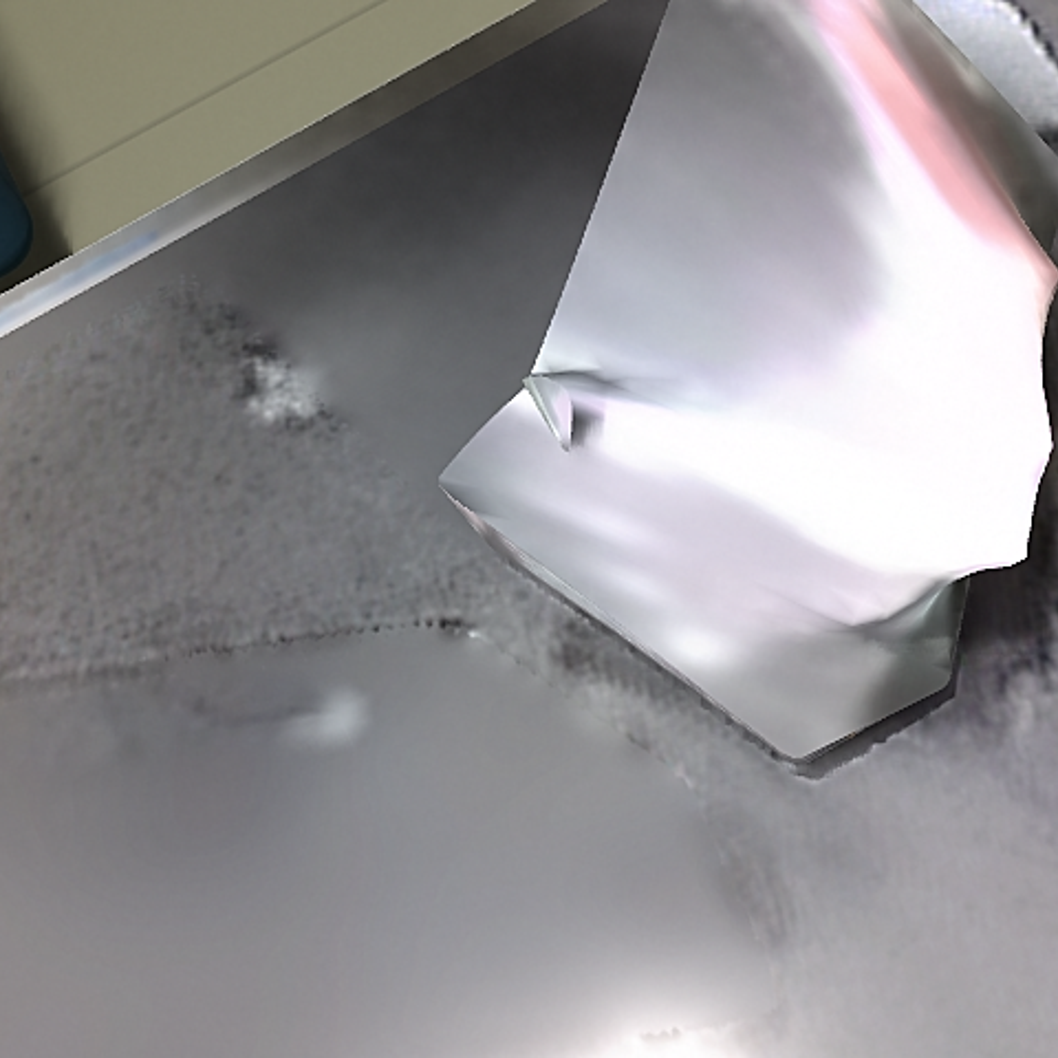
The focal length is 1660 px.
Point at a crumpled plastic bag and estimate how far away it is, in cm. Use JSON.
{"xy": [821, 234], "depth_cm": 29.9}
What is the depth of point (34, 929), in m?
0.344
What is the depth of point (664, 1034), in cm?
31.2
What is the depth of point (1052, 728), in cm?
32.4
